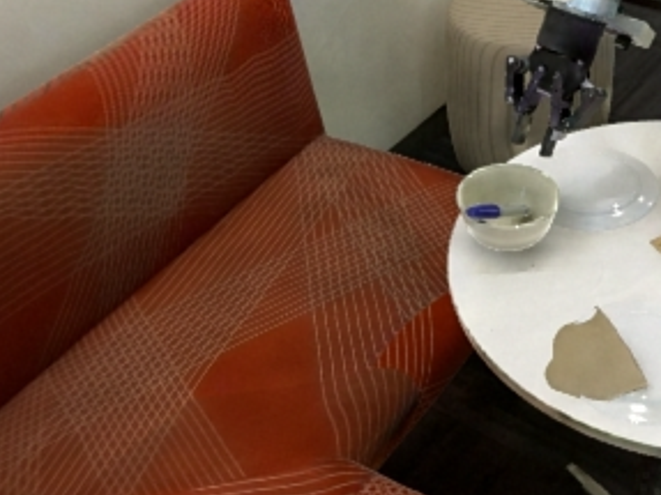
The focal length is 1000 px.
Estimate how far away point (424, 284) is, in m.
1.629
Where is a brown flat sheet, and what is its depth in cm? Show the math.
Pixel: (576, 348)
Edges: (550, 388), (626, 343)
Size in pixels = √((626 − 550)² + (388 − 343)²) = 88 px
True size ≈ 9.9 cm
Distance from the camera = focal length × true size / size in pixels = 1000 × 9.9 / 88 = 112.5 cm
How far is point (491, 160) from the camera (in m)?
2.489
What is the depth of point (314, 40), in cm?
214.4
